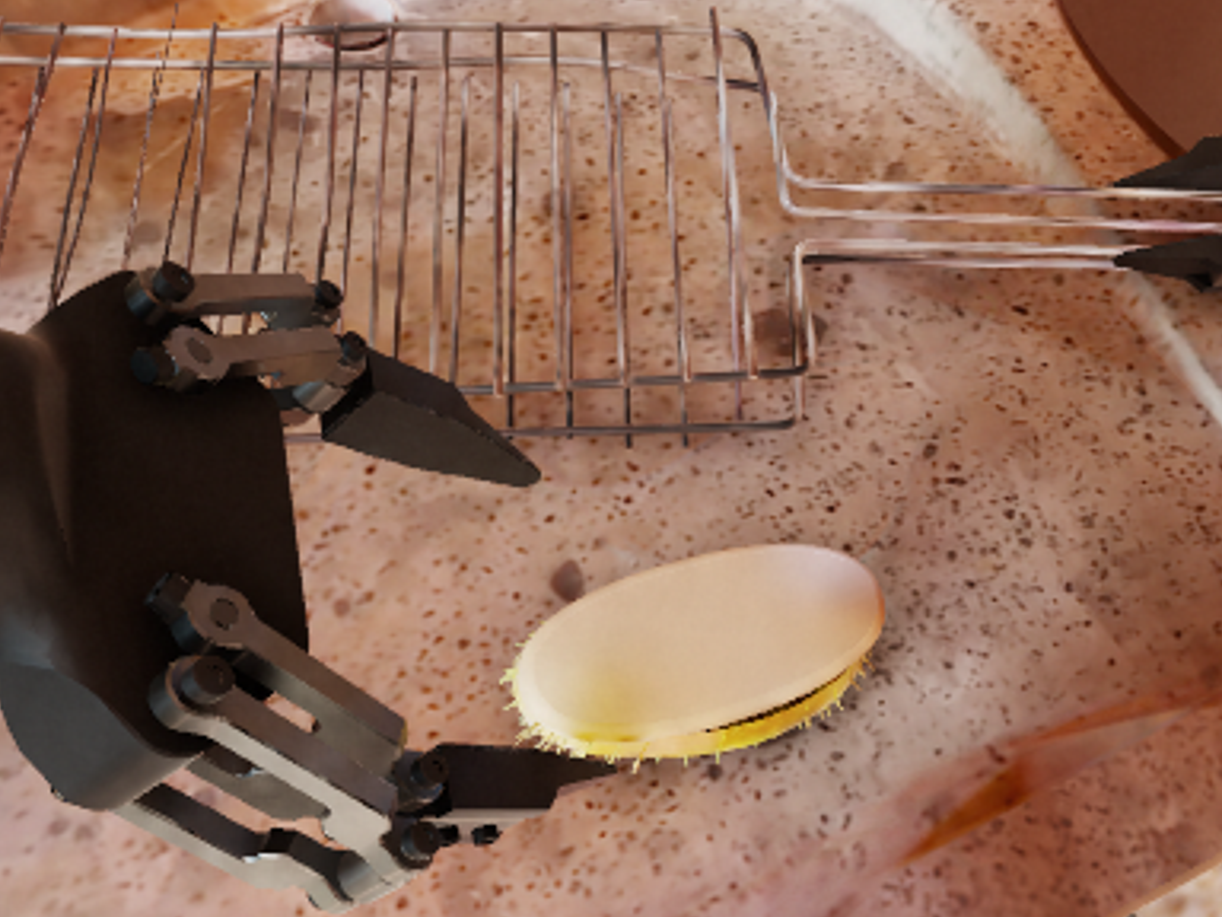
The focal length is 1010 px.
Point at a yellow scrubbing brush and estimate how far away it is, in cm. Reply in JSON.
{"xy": [704, 625], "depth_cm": 30.3}
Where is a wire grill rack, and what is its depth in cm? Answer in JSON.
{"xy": [679, 377], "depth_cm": 32.6}
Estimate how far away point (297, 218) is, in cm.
41.5
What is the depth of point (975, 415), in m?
0.381
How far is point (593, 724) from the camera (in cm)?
28.7
